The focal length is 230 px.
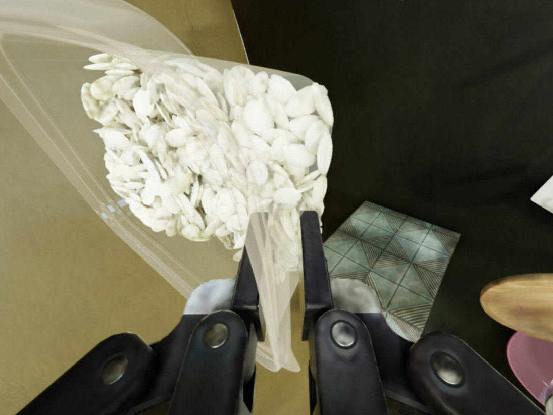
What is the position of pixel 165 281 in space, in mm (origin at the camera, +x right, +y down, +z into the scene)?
(-134, 91, 289)

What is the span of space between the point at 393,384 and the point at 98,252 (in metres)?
0.282

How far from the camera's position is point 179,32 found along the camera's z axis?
25.8 cm

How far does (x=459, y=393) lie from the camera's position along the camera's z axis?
0.038 m

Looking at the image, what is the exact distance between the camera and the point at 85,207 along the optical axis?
0.751 ft

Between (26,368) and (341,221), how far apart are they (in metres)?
0.371

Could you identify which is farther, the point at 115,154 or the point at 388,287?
the point at 388,287

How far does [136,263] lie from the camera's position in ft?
0.869

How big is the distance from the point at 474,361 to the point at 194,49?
343 mm

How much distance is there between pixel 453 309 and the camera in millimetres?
282

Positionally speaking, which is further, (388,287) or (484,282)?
(484,282)

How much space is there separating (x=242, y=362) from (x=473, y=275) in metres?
0.306

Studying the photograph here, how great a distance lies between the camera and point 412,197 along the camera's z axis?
0.248m

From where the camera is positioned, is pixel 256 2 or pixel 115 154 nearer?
pixel 115 154

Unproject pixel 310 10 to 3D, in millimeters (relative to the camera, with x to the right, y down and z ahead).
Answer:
(37, -203, 228)

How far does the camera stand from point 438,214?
236 millimetres

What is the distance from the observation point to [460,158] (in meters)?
0.198

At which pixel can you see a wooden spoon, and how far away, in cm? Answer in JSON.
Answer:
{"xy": [542, 295], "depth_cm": 12.0}
